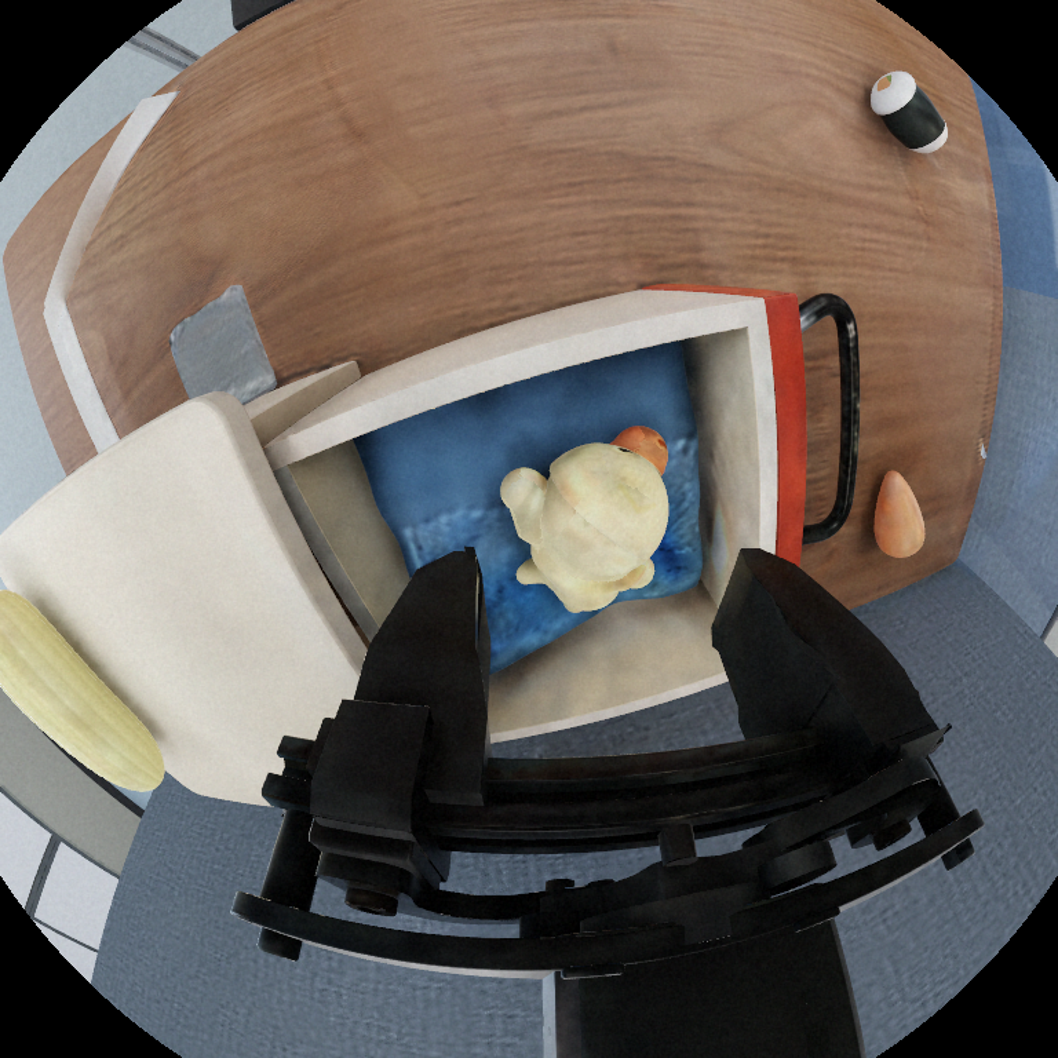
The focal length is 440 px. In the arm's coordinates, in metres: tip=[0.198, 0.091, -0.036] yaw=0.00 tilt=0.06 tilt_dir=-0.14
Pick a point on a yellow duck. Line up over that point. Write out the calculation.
Yellow duck: at (604, 551)
Going straight down, the gripper lands at: (597, 551)
Gap right in the image ≈ 0.002 m
Gap up in the image ≈ 0.000 m
Image right, in the arm's axes = (cos(yaw), sin(yaw)) = (cos(0.00), sin(0.00)) = (1.000, 0.000)
Image up, in the arm's axes = (-sin(yaw), cos(yaw)) = (0.000, 1.000)
Move = gap right × image right + gap up × image up = 0.002 × (1.000, 0.000) + 0.000 × (0.000, 1.000) = (0.002, 0.000) m
Goal = tip + move = (0.198, 0.091) + (0.002, 0.000) = (0.200, 0.091) m
Distance to move = √(0.002² + 0.000²) = 0.002 m
Lined up already (within 0.02 m)? 0.002 < 0.02, so yes
